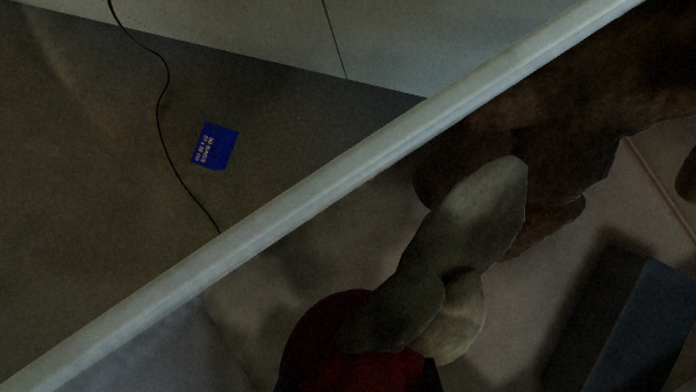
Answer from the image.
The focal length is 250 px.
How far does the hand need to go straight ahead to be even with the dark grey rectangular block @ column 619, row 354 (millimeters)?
39 millimeters

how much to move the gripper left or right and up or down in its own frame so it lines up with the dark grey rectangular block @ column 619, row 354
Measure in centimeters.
17.6 centimeters to the right, then 2.1 centimeters down

